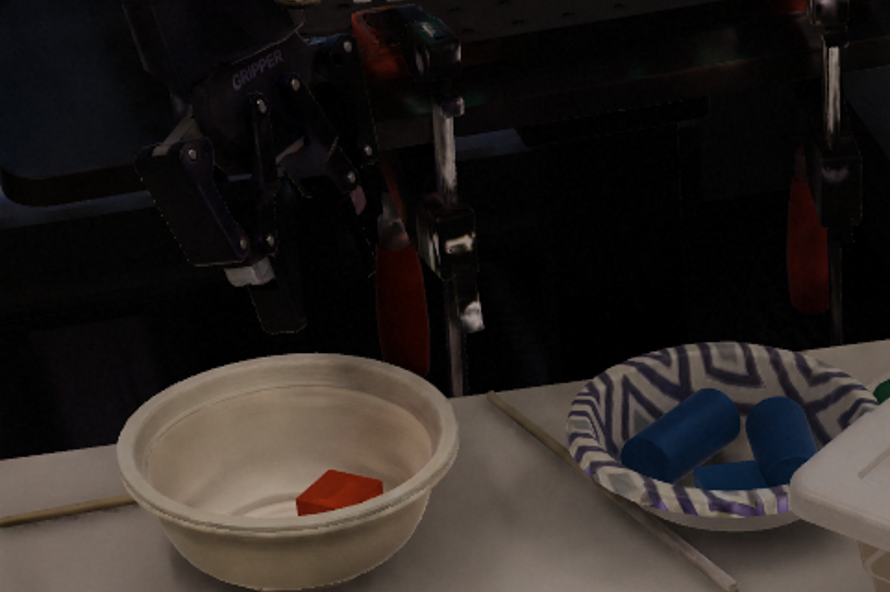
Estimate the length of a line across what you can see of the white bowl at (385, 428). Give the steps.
Real span: about 14.6 cm
Opposite edges: (120, 473), (445, 473)
Span in pixels = 445 - 120 = 325 px
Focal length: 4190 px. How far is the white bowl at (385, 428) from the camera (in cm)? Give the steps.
Depth = focal length * real span / span in pixels = 4190 * 14.6 / 325 = 188.2 cm
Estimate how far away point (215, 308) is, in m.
3.717
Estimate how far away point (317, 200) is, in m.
1.881
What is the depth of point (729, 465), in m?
1.936
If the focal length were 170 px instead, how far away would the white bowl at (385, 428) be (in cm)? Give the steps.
Depth = focal length * real span / span in pixels = 170 * 14.6 / 325 = 7.6 cm
